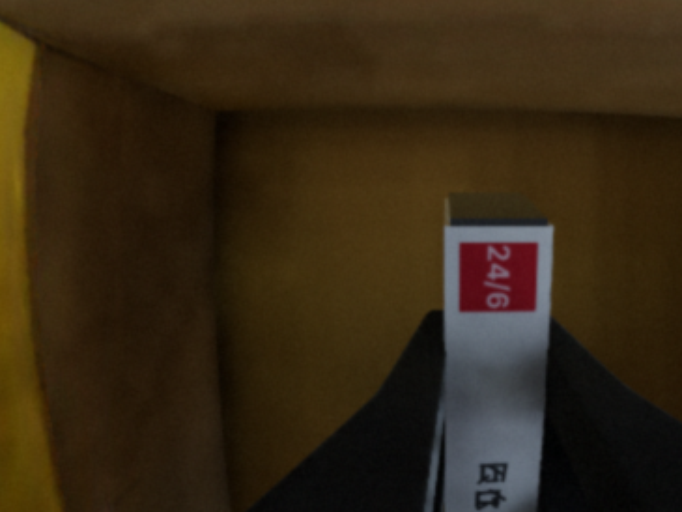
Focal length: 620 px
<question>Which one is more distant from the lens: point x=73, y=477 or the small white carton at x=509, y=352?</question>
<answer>point x=73, y=477</answer>
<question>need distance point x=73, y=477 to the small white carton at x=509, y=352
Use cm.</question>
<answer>8.4</answer>
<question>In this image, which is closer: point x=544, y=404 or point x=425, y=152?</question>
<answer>point x=544, y=404</answer>
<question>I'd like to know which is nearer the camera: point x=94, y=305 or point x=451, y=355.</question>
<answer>point x=451, y=355</answer>
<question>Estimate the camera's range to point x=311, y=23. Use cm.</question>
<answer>8.9</answer>
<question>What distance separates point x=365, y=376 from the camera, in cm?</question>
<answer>18.2</answer>
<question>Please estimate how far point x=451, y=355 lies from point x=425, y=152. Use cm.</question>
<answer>10.0</answer>
